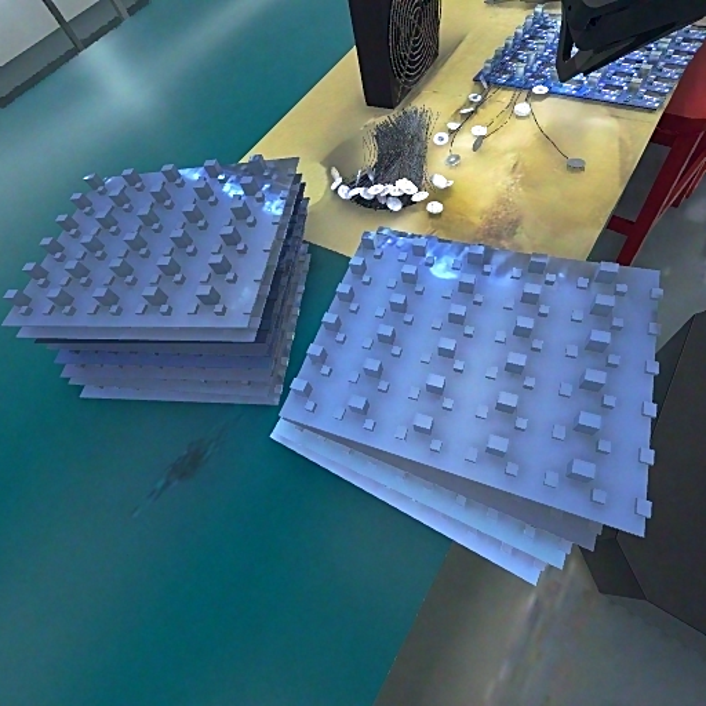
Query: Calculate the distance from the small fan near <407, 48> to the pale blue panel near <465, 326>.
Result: My estimate is 0.383m.
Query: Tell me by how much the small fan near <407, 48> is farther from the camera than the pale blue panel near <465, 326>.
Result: by 0.197m
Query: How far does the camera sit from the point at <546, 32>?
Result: Estimated at 0.458m.
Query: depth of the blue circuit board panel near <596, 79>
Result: Around 0.387m.
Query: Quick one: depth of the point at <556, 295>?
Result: 0.236m from the camera.
